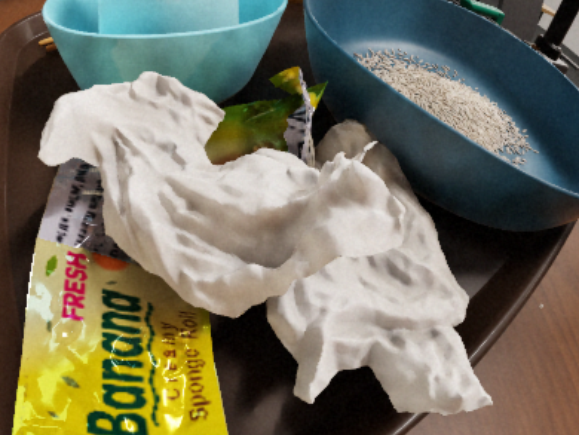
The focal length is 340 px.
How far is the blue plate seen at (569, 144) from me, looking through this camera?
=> 171 mm.
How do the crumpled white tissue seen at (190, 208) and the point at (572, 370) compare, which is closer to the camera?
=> The crumpled white tissue seen at (190, 208).
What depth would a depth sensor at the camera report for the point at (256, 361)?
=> 93 mm.
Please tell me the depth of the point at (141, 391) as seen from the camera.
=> 69 mm.
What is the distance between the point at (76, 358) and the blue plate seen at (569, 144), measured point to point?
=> 270 mm.
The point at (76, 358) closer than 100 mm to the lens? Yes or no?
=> Yes.
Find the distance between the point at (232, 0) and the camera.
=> 127 mm.
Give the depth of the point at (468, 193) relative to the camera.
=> 108 mm.
